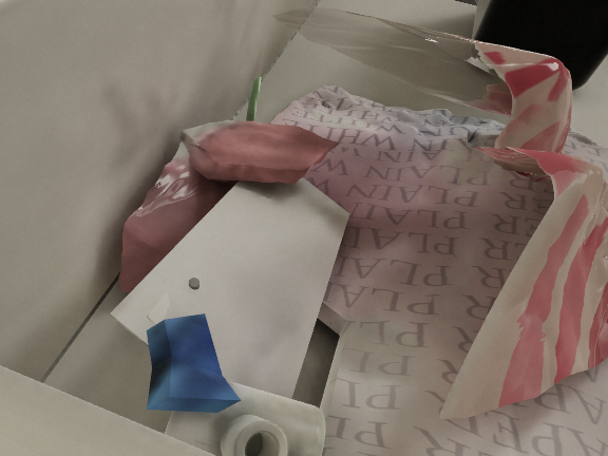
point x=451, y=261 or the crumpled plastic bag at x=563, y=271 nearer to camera The crumpled plastic bag at x=563, y=271 is closest.
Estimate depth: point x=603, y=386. Depth: 0.209 m.
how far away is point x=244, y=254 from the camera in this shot Its depth is about 0.215 m.
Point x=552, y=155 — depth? Close to 0.198 m.
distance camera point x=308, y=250 Maybe 0.242 m.
